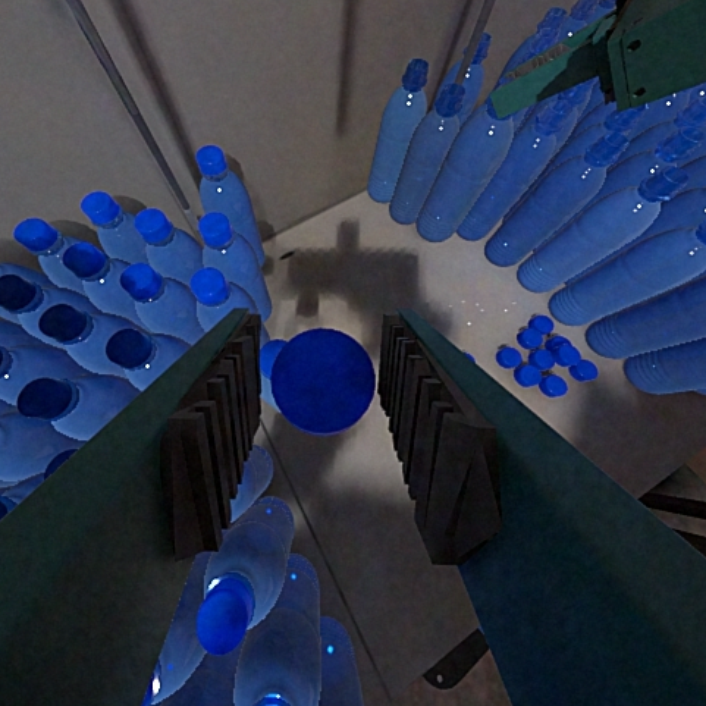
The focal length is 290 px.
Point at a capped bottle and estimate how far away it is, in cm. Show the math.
Position in the image: (276, 658)
Edges: (242, 644), (321, 660)
Span in the image = sqrt((321 - 242)**2 + (660 - 644)**2) = 81 px
Physical span ~ 5.4 cm
Distance = focal length * physical span / span in the image = 290 * 5.4 / 81 = 19.3 cm
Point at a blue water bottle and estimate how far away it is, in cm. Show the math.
Position in the image: (466, 166)
Edges: (427, 240), (497, 117)
Span in the image = sqrt((497 - 427)**2 + (240 - 117)**2) = 142 px
Physical span ~ 16.5 cm
Distance = focal length * physical span / span in the image = 290 * 16.5 / 142 = 33.7 cm
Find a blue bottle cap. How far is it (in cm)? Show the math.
Position in the image: (316, 402)
Edges: (299, 333), (347, 429)
Span in the image = sqrt((347 - 299)**2 + (429 - 333)**2) = 107 px
Physical span ~ 2.8 cm
Distance = focal length * physical span / span in the image = 290 * 2.8 / 107 = 7.6 cm
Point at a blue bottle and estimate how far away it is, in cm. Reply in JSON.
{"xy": [643, 323], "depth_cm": 34.6}
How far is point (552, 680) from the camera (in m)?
0.02
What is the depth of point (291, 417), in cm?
7.3
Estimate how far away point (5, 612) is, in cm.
1.8
